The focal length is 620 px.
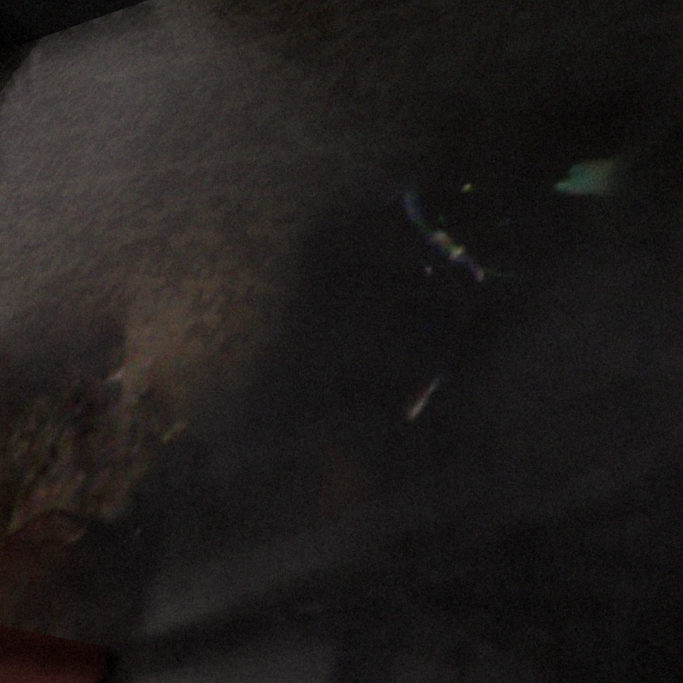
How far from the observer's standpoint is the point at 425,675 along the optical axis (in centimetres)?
30.1

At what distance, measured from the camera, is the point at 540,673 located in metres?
0.280

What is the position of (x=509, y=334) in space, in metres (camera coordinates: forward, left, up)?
(0.389, -0.104, 0.004)

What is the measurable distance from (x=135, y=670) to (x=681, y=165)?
46.8 cm

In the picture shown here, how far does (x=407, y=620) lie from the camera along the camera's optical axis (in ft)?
1.048

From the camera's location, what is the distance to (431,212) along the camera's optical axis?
0.479 meters

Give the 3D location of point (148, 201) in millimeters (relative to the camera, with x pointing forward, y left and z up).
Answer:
(688, 212, 152)

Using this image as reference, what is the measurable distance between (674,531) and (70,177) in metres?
0.793

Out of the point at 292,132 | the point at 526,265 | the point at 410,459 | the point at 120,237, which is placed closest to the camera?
the point at 410,459

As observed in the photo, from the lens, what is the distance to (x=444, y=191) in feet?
1.590

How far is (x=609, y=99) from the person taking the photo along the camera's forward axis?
0.459 m

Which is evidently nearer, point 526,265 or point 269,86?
point 526,265

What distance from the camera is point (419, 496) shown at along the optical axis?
0.356 m

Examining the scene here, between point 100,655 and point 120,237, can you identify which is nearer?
point 100,655

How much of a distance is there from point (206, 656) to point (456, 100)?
0.465 metres

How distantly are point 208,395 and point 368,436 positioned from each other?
15.1cm

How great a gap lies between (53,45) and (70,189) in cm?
51.9

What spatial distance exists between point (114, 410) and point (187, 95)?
1.456 feet

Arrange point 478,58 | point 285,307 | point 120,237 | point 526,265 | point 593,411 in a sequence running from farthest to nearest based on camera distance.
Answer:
point 120,237, point 478,58, point 285,307, point 526,265, point 593,411

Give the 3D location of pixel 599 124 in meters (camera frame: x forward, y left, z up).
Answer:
(0.450, -0.180, 0.151)

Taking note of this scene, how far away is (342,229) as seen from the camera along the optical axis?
515 mm

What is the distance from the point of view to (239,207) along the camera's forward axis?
60.1cm
